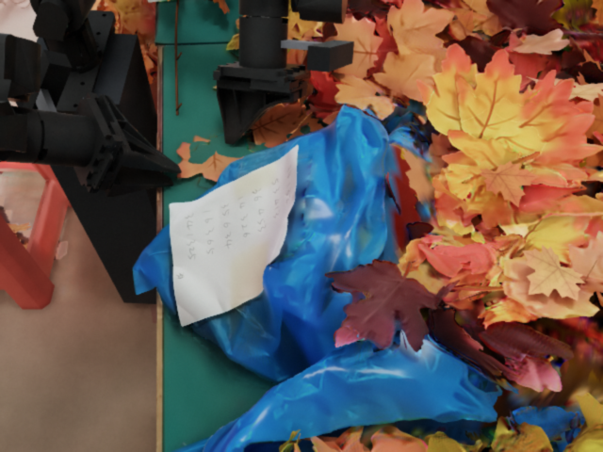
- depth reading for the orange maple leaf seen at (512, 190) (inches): 21.9
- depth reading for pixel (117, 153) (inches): 23.6
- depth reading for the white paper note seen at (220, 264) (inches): 22.3
